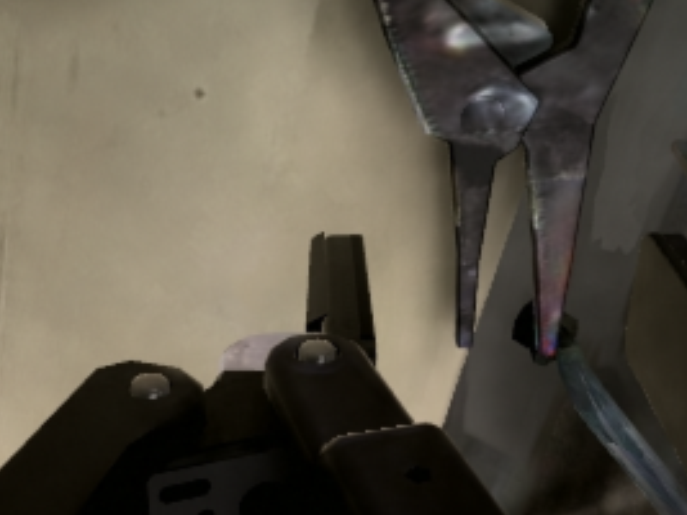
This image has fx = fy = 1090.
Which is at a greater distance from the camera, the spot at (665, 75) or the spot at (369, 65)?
the spot at (665, 75)
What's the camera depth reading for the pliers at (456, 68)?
18.5 cm
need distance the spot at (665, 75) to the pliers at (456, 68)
97.8 cm
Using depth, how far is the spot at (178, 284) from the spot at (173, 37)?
4.9 cm
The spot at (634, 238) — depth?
118.5 cm
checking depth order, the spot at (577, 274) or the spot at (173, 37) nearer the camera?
the spot at (173, 37)
